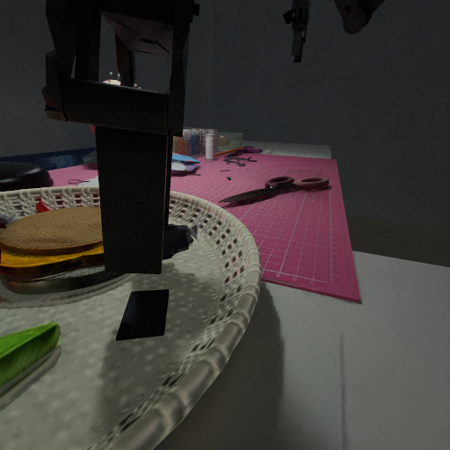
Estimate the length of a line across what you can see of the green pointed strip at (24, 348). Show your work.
Actual size ≈ 1.4 cm
Opposite edges: (12, 332), (34, 362)
Size in the image = √((34 - 12)² + (362 - 332)²) = 37 px
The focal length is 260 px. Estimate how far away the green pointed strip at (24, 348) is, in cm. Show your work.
Distance from the camera = focal length × actual size / size in the image = 260 × 1.4 / 37 = 9.8 cm
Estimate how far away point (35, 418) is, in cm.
7.7
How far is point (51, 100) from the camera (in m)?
0.061
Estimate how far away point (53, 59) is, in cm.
6.1
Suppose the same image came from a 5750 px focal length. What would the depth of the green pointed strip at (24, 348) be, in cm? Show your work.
Distance from the camera = focal length × actual size / size in the image = 5750 × 1.4 / 37 = 217.6 cm
